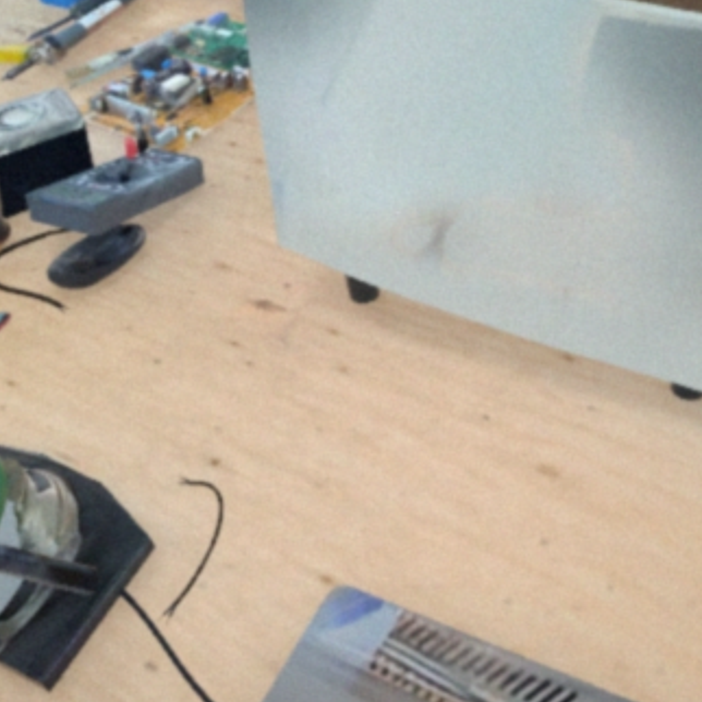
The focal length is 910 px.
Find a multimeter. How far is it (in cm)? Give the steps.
Pixel: (118, 199)
Endpoints: (41, 222), (202, 160)
Apparent size = √((202 - 41)² + (222 - 160)²) = 173 px
True size ≈ 13.2 cm
Distance = focal length · true size / apparent size = 910 · 13.2 / 173 = 69.4 cm
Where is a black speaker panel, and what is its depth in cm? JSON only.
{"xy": [46, 615], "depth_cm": 45.5}
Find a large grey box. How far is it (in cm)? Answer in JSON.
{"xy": [408, 27], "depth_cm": 45.2}
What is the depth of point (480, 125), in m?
0.463
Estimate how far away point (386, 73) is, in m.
0.473
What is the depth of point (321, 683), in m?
0.386
